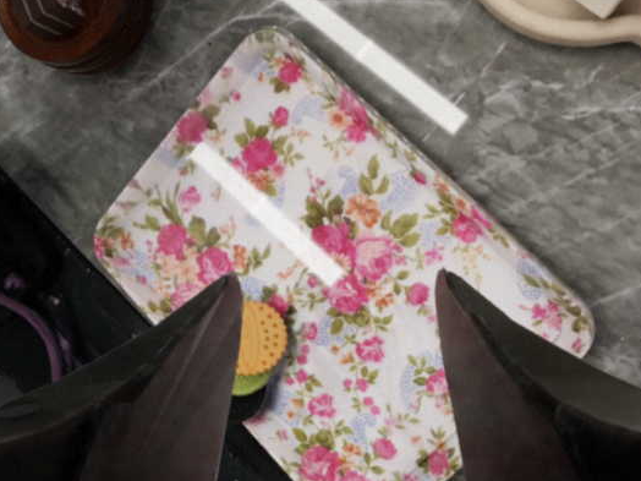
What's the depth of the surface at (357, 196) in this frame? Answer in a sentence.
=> The surface at (357, 196) has a depth from the camera of 0.350 m.
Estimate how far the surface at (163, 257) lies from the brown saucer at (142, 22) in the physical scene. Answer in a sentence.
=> A straight line from the brown saucer at (142, 22) to the surface at (163, 257) would be 0.174 m long.
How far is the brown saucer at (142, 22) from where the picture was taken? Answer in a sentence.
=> From where the picture was taken, the brown saucer at (142, 22) is about 0.390 m away.
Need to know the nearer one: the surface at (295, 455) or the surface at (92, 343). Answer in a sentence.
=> Between the surface at (295, 455) and the surface at (92, 343), the one more in the foreground is the surface at (295, 455).
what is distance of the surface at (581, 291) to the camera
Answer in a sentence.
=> The surface at (581, 291) appears at a camera distance of 0.313 m.
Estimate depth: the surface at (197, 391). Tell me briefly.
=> The scene depth at the surface at (197, 391) is 0.110 m.
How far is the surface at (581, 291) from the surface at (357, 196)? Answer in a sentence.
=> The straight-line distance between the surface at (581, 291) and the surface at (357, 196) is 0.154 m.
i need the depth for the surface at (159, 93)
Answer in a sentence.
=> The camera's distance to the surface at (159, 93) comes out to 0.398 m.
